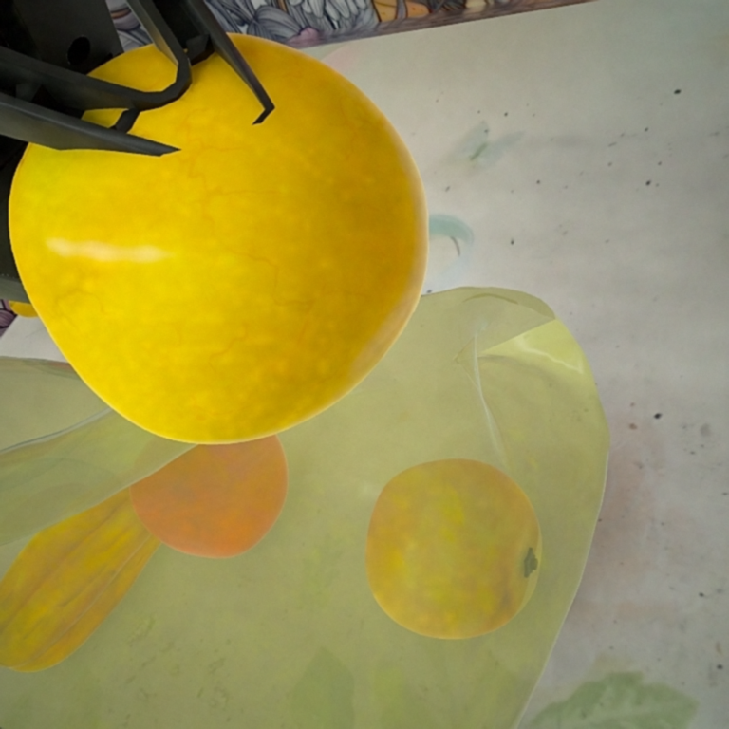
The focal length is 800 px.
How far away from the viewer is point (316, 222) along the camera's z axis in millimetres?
112

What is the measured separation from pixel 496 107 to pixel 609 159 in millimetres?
106

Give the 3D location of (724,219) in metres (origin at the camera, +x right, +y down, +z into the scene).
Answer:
(0.160, -0.064, 0.357)

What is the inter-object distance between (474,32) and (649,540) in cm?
40.4

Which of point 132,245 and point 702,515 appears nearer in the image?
point 132,245

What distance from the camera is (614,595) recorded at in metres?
0.287

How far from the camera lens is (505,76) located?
20.18 inches

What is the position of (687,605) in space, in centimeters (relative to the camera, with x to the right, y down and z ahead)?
(11.0, 8.2, 27.2)

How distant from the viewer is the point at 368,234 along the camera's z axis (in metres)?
0.118

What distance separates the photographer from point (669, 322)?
0.341m

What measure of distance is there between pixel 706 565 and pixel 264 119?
23.5cm

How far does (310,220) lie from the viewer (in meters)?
0.112

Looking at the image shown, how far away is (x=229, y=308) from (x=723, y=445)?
9.59 inches

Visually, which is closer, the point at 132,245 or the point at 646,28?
the point at 132,245

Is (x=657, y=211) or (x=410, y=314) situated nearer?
(x=410, y=314)

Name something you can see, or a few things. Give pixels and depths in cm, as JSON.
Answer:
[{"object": "yellow round fruit", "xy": [308, 231], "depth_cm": 11.2}]

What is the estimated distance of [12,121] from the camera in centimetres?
10.9

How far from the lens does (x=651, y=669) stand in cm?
26.7
